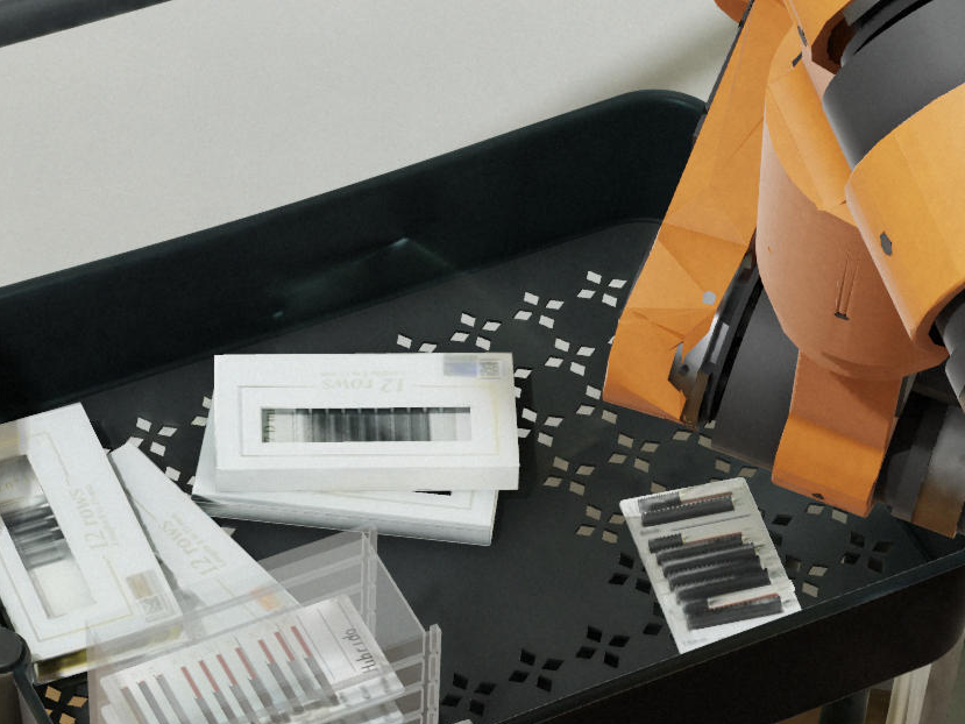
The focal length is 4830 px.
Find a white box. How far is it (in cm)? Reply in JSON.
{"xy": [270, 444], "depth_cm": 186.0}
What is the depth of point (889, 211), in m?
1.003
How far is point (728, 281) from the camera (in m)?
1.382
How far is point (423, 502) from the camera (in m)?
1.860
